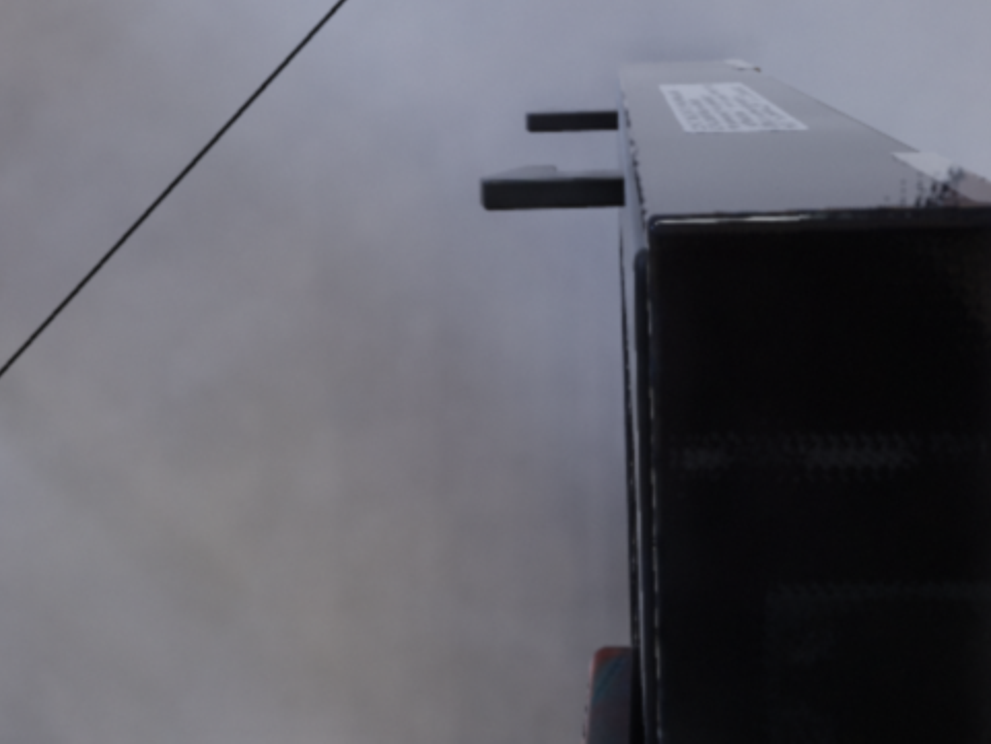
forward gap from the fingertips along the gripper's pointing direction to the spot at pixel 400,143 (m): 0.259
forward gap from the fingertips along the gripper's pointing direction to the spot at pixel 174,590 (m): 0.263
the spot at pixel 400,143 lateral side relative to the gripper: left
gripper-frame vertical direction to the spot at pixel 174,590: down
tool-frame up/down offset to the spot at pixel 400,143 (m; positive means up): 0.047
